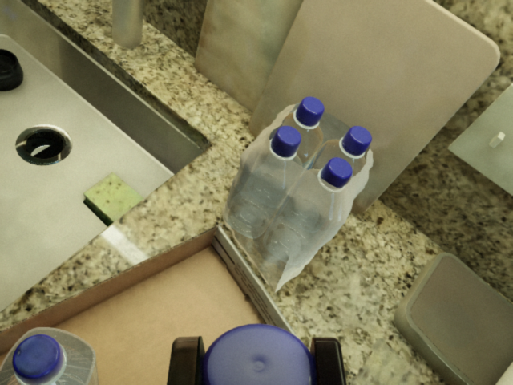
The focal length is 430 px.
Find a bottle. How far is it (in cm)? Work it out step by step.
Pixel: (344, 171)
Edge pixels: (325, 181), (339, 157)
Size in pixels = sqrt((339 - 325)**2 + (181 - 157)**2) = 28 px
True size ~ 3.0 cm
Depth = focal length * true size / size in pixels = 430 * 3.0 / 28 = 46.1 cm
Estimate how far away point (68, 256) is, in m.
0.646
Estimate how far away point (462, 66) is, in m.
0.466
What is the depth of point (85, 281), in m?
0.494
